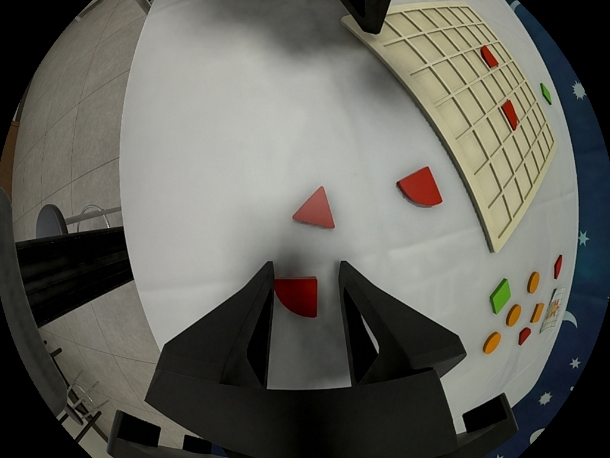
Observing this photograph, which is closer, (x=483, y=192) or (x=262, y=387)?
(x=262, y=387)

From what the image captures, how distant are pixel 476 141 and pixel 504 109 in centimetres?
6.6

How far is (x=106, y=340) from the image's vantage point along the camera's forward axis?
877 millimetres

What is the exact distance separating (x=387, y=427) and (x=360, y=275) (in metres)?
0.07

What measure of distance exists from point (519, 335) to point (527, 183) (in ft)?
0.60

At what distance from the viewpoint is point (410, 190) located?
118mm

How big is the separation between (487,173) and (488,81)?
10.2 centimetres

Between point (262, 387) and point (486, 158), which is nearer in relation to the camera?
point (262, 387)

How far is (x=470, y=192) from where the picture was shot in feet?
0.41

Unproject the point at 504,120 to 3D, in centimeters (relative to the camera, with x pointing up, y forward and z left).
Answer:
(10.0, 11.9, -18.5)

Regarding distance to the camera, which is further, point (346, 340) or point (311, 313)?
point (311, 313)

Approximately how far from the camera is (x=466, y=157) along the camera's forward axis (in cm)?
12.1

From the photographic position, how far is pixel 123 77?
0.73 meters

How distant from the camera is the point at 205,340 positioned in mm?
47

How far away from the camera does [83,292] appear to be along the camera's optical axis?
0.551 feet

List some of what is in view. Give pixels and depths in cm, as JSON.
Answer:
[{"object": "cream grid board", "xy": [469, 115], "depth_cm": 11.8}, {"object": "green tile", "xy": [504, 295], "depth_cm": 13.2}]

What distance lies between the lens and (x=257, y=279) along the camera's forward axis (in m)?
0.09

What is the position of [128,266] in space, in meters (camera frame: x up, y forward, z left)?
(-0.068, 0.292, 0.317)
